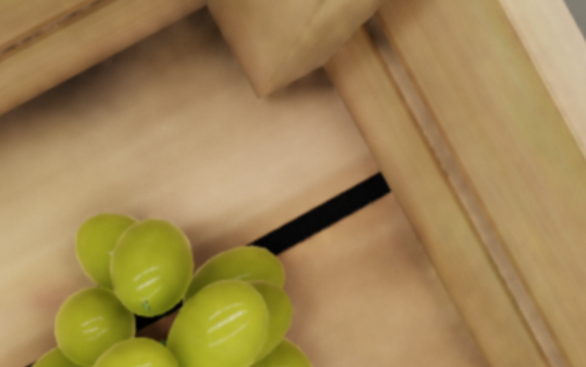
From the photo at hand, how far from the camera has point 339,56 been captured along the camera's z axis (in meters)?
0.24

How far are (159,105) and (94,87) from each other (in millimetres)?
17

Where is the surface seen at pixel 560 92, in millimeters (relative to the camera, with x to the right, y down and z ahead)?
(35, -12, 136)

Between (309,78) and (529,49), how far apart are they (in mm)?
133

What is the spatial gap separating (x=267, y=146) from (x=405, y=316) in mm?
57

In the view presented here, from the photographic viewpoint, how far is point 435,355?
0.27 m

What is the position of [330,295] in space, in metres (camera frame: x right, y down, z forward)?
(0.010, 0.029, 0.265)

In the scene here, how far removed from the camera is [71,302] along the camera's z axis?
0.764 feet

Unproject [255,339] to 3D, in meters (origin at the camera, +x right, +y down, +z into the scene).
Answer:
(-0.008, 0.032, 0.207)

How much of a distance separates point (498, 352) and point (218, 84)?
0.10 meters

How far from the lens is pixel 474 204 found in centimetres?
20.7

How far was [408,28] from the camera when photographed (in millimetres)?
181

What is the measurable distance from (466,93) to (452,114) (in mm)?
13

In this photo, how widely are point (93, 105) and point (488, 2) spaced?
143 mm

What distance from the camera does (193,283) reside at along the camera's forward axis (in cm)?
24.7

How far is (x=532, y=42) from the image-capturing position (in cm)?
13.6

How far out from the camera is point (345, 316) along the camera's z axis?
0.27 m

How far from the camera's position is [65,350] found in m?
0.23
